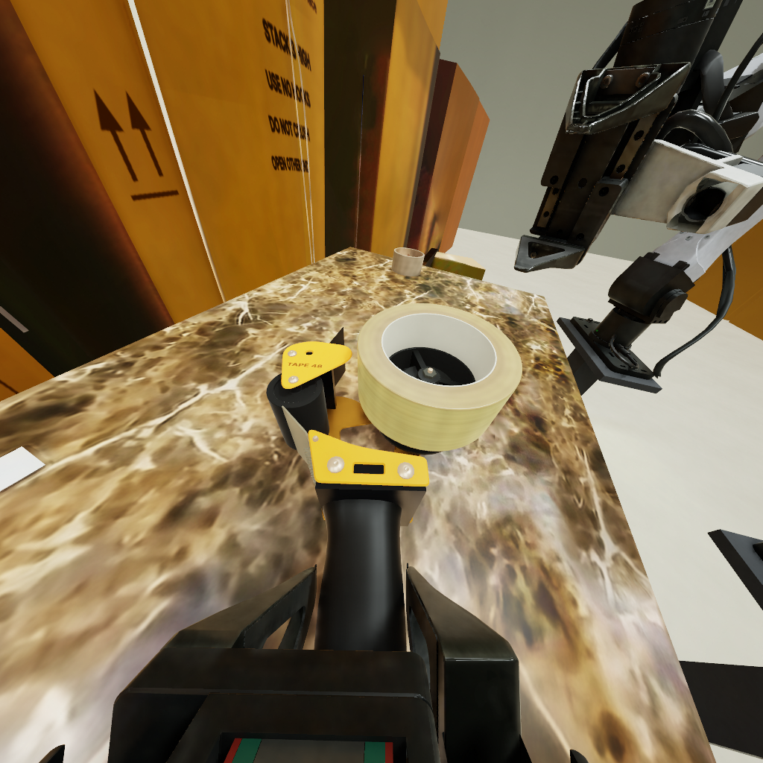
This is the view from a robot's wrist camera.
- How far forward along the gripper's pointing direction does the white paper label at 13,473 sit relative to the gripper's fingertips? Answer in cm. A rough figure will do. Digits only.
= 6
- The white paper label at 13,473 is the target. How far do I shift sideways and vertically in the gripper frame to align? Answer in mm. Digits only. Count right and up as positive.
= [-282, 40]
